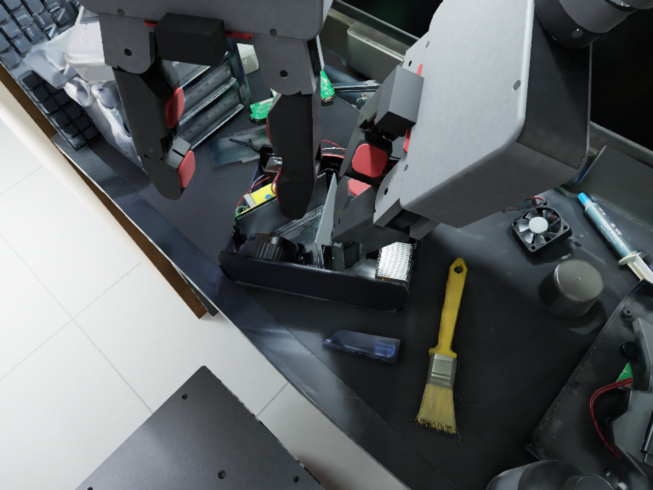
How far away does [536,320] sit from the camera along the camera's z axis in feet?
1.622

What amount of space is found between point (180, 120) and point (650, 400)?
597 mm

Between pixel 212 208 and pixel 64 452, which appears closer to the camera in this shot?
pixel 212 208

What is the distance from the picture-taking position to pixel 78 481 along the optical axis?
1.125 meters

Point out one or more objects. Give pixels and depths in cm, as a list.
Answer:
- yellow paintbrush (434,413): 43.7 cm
- dark flat sheet (221,147): 64.2 cm
- dark grey round cap (572,289): 46.3 cm

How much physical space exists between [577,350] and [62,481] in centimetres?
120.8

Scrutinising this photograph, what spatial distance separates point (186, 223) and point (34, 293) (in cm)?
108.4

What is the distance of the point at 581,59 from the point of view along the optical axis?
0.243 metres

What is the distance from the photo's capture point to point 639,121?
44.9 centimetres

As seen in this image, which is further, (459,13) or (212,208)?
(212,208)

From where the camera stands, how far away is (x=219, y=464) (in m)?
0.756

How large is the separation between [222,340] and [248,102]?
792 millimetres

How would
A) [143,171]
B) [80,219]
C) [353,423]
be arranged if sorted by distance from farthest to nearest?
[80,219] > [143,171] > [353,423]

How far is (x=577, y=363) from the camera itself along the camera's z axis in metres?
0.469

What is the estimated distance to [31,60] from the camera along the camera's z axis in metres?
0.514

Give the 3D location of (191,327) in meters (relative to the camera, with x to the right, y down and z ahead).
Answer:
(-0.381, 0.232, 1.308)

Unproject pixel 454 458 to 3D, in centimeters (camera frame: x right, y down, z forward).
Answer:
(12.0, 20.0, 43.3)

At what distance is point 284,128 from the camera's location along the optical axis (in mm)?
377
